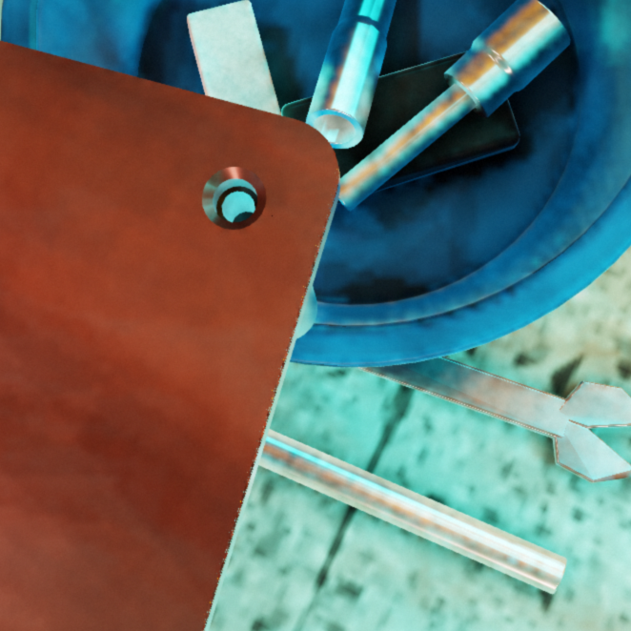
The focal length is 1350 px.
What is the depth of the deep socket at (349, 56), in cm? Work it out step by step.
True span: about 2.1 cm
Opposite edges: (326, 51), (381, 65)
Span in the image = sqrt((381 - 326)^2 + (65 - 51)^2) = 57 px
Distance from the camera = focal length * true span / span in the image = 1350 * 2.1 / 57 = 49.7 cm
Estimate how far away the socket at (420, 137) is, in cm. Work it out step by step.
True span: about 10.4 cm
Opposite edges: (346, 208), (552, 13)
Span in the image = sqrt((552 - 346)^2 + (208 - 13)^2) = 284 px
Distance from the camera = focal length * true span / span in the image = 1350 * 10.4 / 284 = 49.4 cm
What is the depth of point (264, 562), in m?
0.506
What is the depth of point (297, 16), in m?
0.553
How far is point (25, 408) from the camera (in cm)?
25.9
